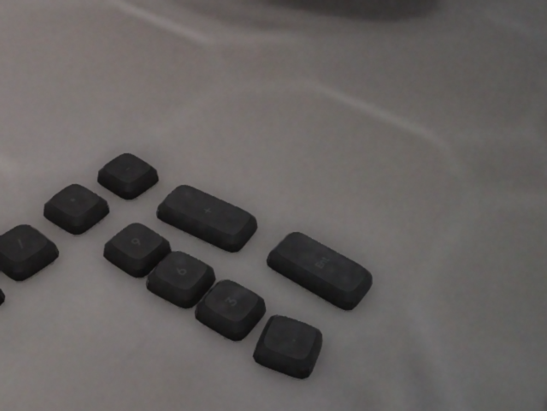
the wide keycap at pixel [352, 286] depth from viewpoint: 23.0 cm
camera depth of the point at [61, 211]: 24.3 cm
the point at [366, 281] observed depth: 23.4 cm
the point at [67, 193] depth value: 25.0 cm
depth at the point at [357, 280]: 23.2 cm
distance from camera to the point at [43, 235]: 23.4 cm
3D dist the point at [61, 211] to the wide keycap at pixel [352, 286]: 10.4 cm
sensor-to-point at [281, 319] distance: 21.7 cm
